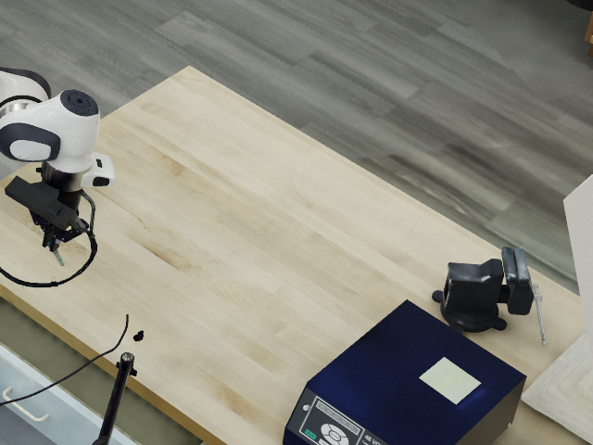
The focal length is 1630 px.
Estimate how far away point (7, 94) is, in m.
2.849
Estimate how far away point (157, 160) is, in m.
3.542
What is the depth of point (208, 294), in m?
3.253
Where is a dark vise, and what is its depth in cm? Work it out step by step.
Pixel: (469, 292)
Edges: (440, 307), (541, 295)
Apparent size = sqrt((541 - 440)^2 + (307 - 295)^2) = 102 px
Physical size ≈ 20.5 cm
Distance from the camera = focal length * physical size / apparent size = 1630 * 20.5 / 102 = 327.6 cm
